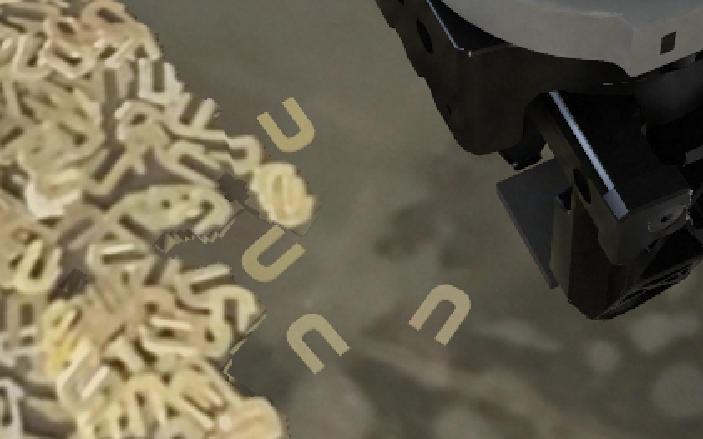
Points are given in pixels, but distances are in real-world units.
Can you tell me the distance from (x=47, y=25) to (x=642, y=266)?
5.85 inches

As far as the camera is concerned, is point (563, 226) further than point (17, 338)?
No

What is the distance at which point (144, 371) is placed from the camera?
423 mm

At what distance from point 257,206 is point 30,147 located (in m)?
0.05

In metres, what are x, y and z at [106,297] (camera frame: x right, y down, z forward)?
(-0.046, 0.015, 0.430)

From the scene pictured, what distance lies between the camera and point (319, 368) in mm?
427

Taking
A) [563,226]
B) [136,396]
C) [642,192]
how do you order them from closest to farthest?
[642,192], [563,226], [136,396]

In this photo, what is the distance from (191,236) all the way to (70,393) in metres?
0.04

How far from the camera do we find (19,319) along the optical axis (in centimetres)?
42.9

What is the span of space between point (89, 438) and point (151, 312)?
2.6 centimetres

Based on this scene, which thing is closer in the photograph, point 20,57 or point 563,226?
point 563,226

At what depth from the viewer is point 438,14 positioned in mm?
331

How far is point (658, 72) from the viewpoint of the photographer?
332mm

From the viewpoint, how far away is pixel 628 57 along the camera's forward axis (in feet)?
1.04

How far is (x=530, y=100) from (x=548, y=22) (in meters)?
0.02

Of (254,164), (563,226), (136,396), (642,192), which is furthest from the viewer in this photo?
(254,164)

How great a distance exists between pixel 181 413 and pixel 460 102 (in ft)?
0.35

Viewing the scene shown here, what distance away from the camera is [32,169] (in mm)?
444

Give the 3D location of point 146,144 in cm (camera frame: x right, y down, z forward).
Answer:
(-4.0, -1.5, 44.7)

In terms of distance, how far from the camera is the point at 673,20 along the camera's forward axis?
31.4 cm

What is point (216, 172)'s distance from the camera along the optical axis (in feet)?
1.46

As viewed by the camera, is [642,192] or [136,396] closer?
[642,192]

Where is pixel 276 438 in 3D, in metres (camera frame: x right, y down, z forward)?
(-0.014, 0.040, 0.418)
